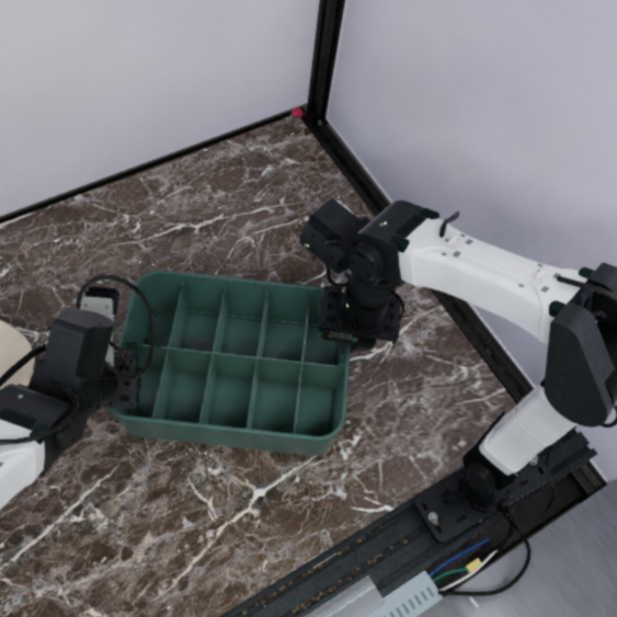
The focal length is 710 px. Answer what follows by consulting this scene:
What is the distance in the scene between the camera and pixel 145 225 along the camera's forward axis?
118.1cm

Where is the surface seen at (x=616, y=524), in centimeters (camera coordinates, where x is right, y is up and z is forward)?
(43.7, -30.7, 100.2)

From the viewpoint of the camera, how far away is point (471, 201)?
3.548 ft

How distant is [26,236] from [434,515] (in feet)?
2.502

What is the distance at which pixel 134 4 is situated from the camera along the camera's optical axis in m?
1.001

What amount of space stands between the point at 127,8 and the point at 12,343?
501 mm

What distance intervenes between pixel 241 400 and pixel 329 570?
258 mm

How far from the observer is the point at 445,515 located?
3.167 ft

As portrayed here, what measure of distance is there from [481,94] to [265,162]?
43.7 centimetres

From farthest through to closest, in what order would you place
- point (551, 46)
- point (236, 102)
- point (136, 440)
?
point (236, 102)
point (136, 440)
point (551, 46)

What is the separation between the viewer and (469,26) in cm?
93.7

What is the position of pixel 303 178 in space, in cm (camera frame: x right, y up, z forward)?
(-1.0, 23.0, 126.6)

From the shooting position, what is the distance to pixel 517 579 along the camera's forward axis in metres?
0.911

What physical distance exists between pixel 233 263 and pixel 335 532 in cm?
45.6

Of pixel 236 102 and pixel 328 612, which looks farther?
pixel 236 102

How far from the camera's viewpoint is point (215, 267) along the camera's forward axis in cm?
115.3

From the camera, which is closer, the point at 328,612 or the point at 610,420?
the point at 328,612

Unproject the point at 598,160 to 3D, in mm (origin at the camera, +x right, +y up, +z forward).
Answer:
(339, 172, 836)

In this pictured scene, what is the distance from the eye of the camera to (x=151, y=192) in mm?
1217

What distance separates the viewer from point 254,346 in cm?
104.9

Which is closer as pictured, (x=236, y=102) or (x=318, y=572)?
(x=318, y=572)

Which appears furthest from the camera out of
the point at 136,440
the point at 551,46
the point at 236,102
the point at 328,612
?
the point at 236,102

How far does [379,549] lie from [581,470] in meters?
0.353
